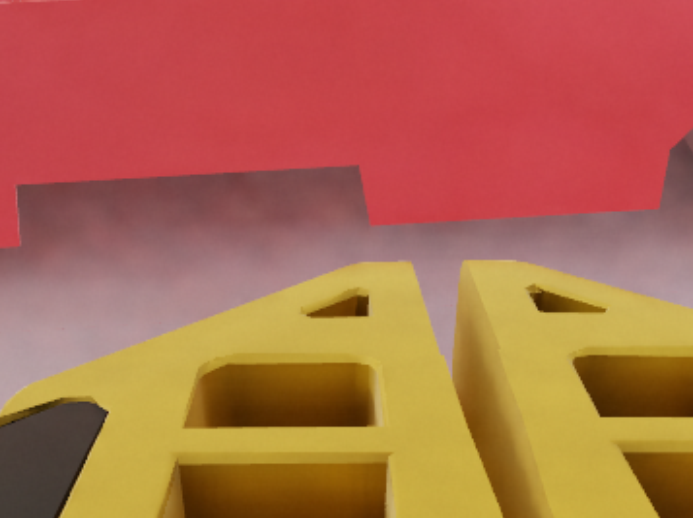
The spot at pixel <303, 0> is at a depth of 5.2in.
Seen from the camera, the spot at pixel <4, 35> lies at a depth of 5.2in.
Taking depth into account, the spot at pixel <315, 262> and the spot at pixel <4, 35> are 2.5in apart.
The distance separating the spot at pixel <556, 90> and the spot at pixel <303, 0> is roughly 1.4in.
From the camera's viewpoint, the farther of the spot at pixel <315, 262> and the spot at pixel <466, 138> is the spot at pixel <315, 262>.
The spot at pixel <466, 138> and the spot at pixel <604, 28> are 0.9in apart.
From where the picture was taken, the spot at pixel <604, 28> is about 5.4in away.
